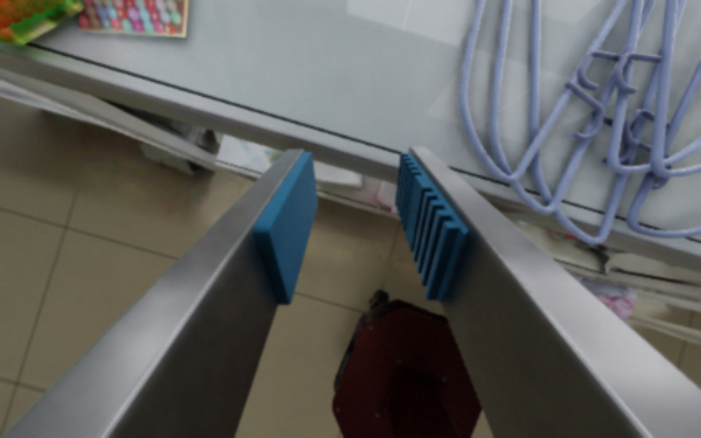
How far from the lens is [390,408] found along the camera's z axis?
0.738 metres

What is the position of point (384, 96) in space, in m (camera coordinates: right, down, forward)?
(0.024, -0.086, 0.151)

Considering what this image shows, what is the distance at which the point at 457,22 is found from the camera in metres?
0.153

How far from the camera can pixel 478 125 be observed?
15.2 cm

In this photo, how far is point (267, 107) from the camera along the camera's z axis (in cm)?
15.0

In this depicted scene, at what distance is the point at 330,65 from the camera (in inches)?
5.94

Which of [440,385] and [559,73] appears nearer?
[559,73]

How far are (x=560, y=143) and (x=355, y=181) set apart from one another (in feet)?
1.401

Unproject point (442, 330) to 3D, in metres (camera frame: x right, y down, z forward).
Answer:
(0.334, 0.403, 0.777)

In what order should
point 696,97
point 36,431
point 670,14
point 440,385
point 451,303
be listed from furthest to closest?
point 440,385 → point 696,97 → point 670,14 → point 451,303 → point 36,431

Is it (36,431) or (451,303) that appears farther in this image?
(451,303)

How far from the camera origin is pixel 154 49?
0.489 feet

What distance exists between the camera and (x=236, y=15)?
150 millimetres

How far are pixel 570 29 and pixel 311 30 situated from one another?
185 millimetres

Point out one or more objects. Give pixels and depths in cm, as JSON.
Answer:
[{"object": "lilac hanger", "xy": [663, 73], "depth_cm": 13.5}]

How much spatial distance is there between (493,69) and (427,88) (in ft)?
0.161

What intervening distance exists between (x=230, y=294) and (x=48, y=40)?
0.855 feet

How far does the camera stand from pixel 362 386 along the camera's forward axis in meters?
0.770
